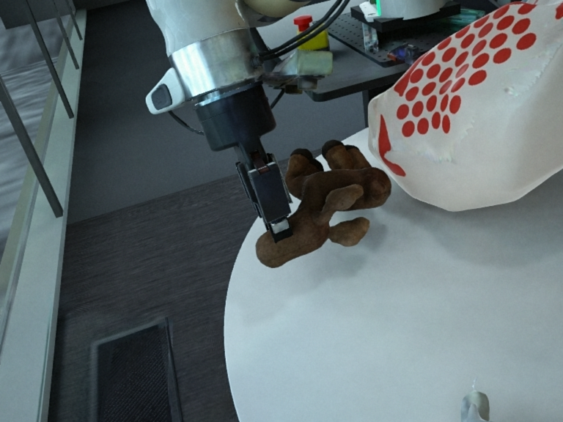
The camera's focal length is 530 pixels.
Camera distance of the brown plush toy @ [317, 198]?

~59.9 centimeters.

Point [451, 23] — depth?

~113.6 centimeters.

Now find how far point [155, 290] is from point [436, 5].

~137.3 centimeters.

